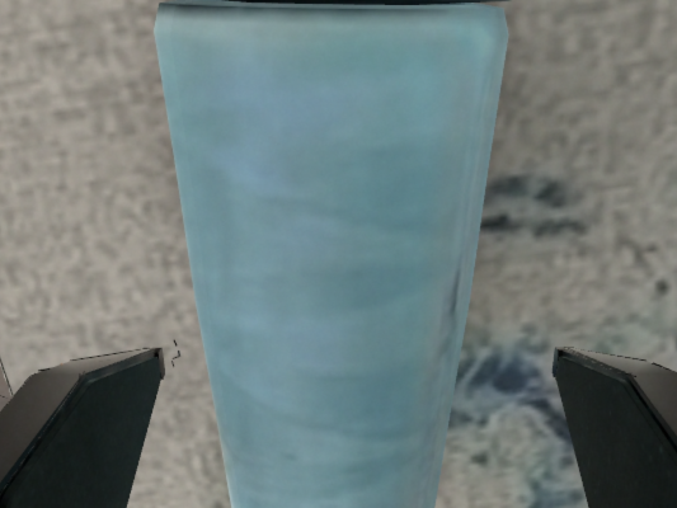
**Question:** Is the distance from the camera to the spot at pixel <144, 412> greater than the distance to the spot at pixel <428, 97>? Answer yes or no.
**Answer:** yes

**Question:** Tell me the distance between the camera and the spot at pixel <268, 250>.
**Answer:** 8.9 centimetres

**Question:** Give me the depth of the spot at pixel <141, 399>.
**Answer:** 11.1 centimetres

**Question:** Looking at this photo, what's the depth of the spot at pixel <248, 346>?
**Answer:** 9.7 centimetres

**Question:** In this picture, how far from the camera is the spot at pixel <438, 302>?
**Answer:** 9.7 centimetres

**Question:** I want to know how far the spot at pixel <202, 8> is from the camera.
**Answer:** 8.1 centimetres

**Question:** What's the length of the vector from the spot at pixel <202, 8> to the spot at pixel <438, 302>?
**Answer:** 5.0 centimetres

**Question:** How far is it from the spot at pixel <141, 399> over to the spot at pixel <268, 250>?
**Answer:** 4.0 centimetres

